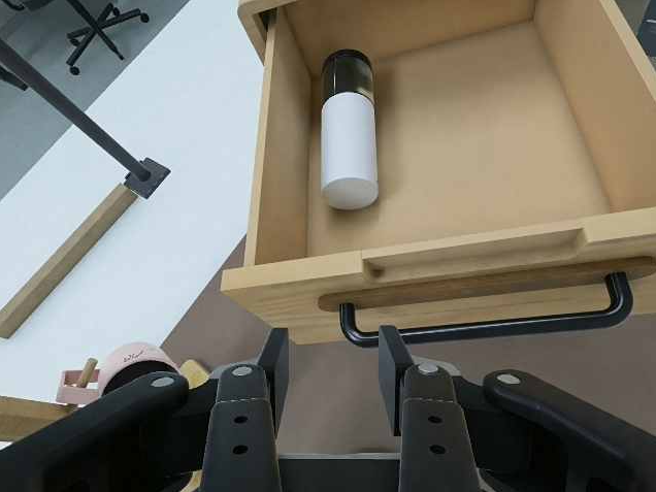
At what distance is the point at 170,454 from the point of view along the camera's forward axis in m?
0.095

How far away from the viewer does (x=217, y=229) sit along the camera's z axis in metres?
0.721

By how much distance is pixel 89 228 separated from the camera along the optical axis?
773 mm

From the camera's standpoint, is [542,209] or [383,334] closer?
[383,334]

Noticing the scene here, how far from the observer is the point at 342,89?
431 millimetres

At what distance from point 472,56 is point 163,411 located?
0.513 meters

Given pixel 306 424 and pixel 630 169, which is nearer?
pixel 630 169

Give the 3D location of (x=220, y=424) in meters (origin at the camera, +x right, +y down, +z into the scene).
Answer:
(-0.020, 0.032, 0.073)

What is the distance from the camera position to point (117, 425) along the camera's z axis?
8.3 cm

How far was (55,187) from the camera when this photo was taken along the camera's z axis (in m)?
0.924

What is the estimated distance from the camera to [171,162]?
0.842 metres

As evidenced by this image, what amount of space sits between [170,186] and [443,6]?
23.11 inches

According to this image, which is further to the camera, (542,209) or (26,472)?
(542,209)

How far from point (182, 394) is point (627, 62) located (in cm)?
35.5

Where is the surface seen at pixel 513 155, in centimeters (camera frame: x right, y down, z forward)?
(18.5, -9.1, 40.2)

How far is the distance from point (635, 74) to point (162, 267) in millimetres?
690

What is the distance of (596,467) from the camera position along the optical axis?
0.246ft
